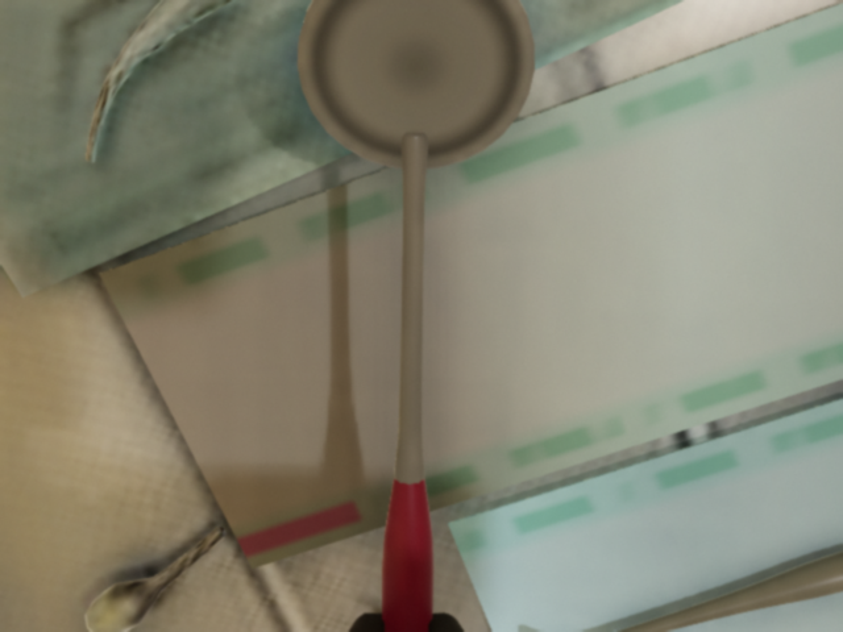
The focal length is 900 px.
How much more must the gripper move forward for its fingers to be level with the beige dental probe located at 783,589? (in metres) Answer: 0.019 meters
How far do I need to slide sideways to line up with the beige dental probe located at 783,589? (in metres) Answer: right: 0.056 meters
